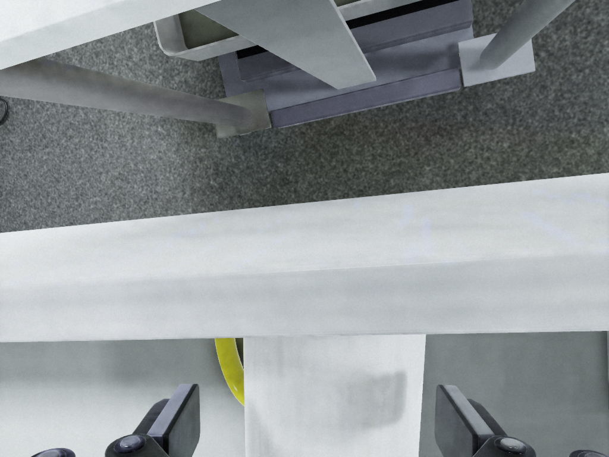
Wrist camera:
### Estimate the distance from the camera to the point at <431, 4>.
74.9 cm

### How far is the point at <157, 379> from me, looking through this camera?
28.1 cm

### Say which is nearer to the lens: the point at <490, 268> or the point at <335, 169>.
The point at <490, 268>

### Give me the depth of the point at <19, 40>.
20.8 cm

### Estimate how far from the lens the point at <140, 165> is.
104.7 cm

